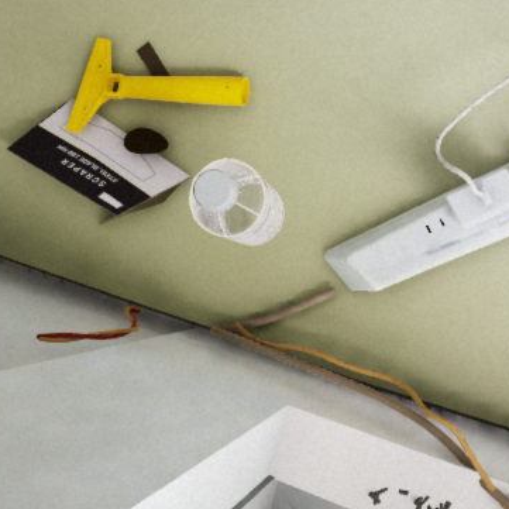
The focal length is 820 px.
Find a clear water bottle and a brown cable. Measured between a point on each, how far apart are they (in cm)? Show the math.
Clear water bottle: at (255, 226), depth ≈ 67.6 cm
Brown cable: at (419, 418), depth ≈ 65.6 cm
Offset across the image ≈ 20.1 cm
Depth offset = 67.6 - 65.6 = 2.0 cm
Distance = sqrt(offset across the image^2 + depth offset^2) = sqrt(20.1^2 + 2.0^2) = 20.2 cm
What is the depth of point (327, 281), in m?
0.792
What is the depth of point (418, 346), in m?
0.757
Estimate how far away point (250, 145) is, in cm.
82.7
